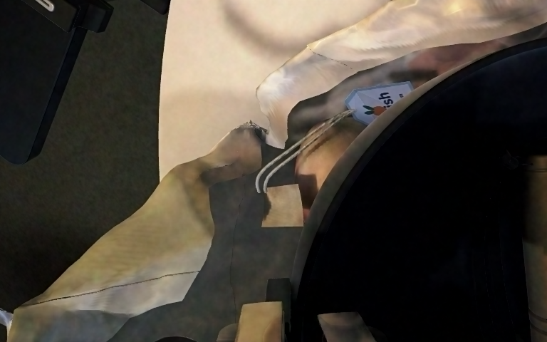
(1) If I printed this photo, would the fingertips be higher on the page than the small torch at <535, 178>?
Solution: No.
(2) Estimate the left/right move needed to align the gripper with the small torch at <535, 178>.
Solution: About 90 mm right.
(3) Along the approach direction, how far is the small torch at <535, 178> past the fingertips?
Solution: About 32 mm, forward only.
